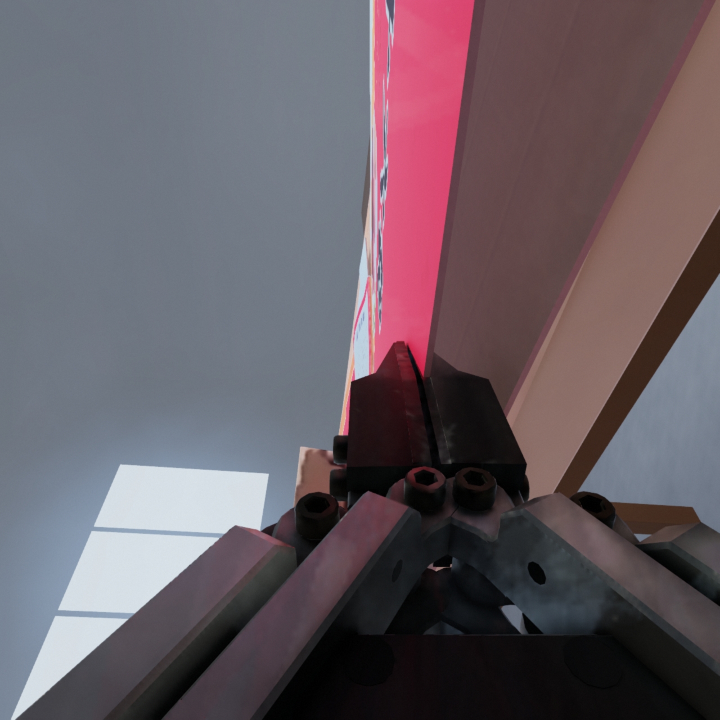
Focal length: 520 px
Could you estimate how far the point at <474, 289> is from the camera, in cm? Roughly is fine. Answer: 14 cm
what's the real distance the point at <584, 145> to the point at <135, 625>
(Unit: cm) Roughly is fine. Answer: 9 cm
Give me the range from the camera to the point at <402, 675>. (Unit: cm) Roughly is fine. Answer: 4 cm
